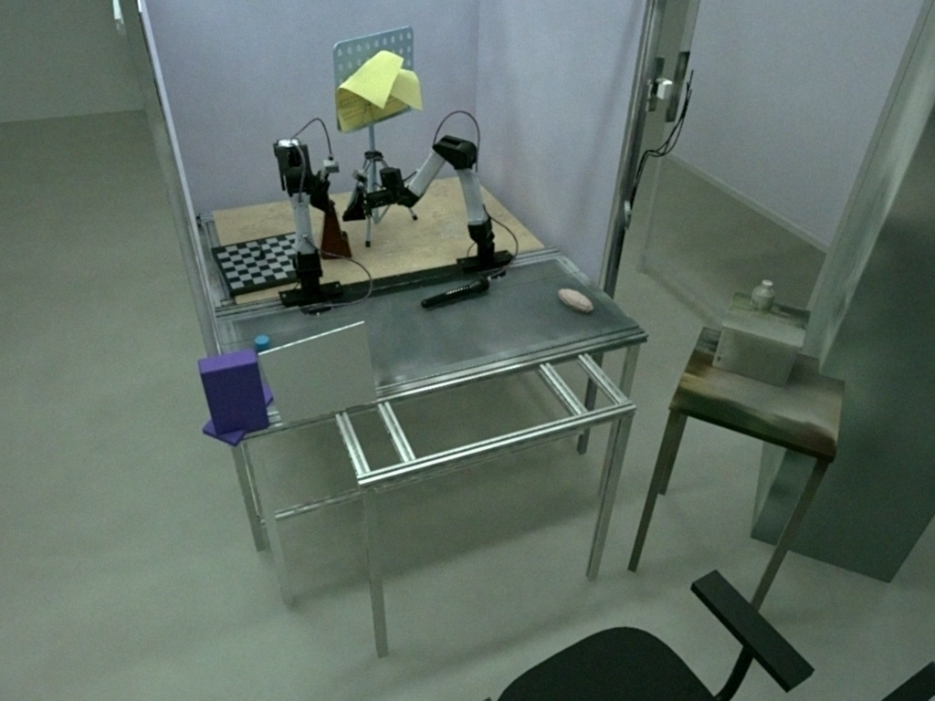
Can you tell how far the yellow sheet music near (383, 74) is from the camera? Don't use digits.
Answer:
Two hundred nineteen centimetres.
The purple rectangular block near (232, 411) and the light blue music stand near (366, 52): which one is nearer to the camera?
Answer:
The purple rectangular block.
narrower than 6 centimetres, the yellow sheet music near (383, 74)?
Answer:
Nope.
